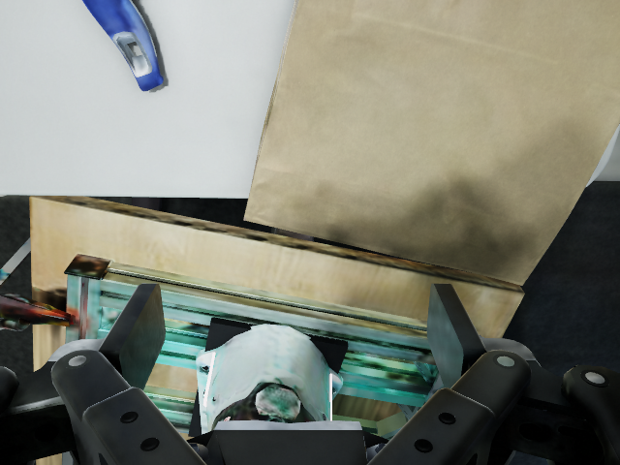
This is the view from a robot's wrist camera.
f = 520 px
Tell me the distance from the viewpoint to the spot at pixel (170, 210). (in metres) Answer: 1.399 metres.
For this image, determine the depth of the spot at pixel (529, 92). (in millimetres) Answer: 378 millimetres.
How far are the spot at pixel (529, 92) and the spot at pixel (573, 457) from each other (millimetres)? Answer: 318 millimetres.
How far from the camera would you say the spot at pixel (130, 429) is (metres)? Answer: 0.097 metres.
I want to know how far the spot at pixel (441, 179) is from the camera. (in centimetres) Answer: 40.7 centimetres.
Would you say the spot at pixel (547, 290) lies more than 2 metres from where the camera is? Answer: No.
